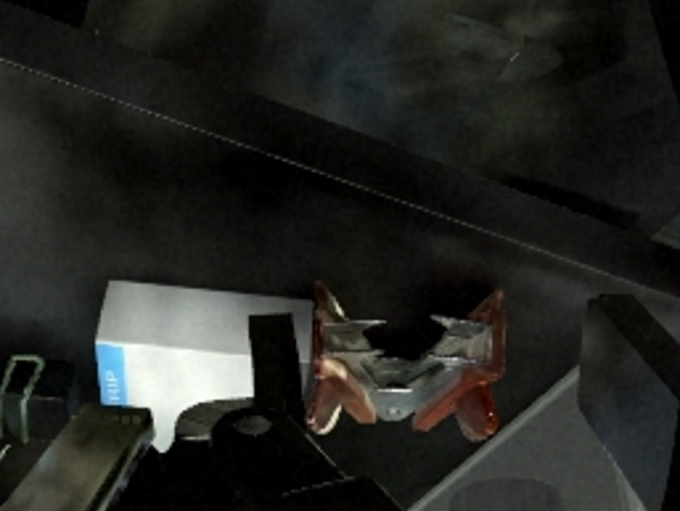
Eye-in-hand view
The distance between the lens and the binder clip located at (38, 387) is 25.5 centimetres.
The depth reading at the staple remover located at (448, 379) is 22.8 centimetres.
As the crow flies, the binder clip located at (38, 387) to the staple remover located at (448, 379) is 11.5 centimetres.
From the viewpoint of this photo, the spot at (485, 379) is 21.7 centimetres away.
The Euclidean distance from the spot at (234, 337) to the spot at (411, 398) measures 5.0 centimetres.
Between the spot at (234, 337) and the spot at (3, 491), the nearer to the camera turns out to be the spot at (234, 337).
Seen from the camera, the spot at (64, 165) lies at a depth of 21.1 centimetres.
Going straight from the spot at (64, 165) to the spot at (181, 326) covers 4.9 centimetres.
